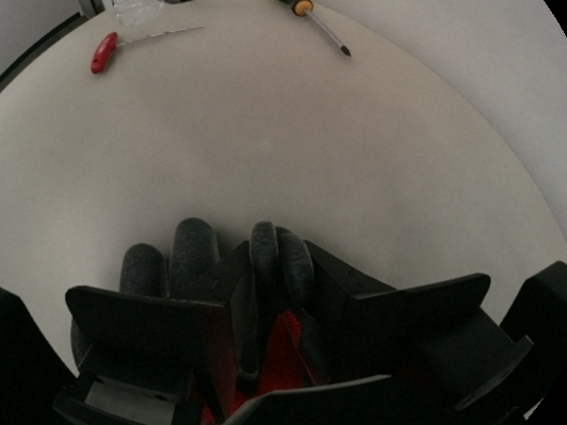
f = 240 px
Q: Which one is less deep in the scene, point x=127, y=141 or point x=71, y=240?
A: Point x=71, y=240.
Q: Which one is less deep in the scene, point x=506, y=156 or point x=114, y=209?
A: Point x=114, y=209.
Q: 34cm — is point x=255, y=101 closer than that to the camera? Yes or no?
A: Yes.
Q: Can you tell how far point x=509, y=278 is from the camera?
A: 13.1cm.
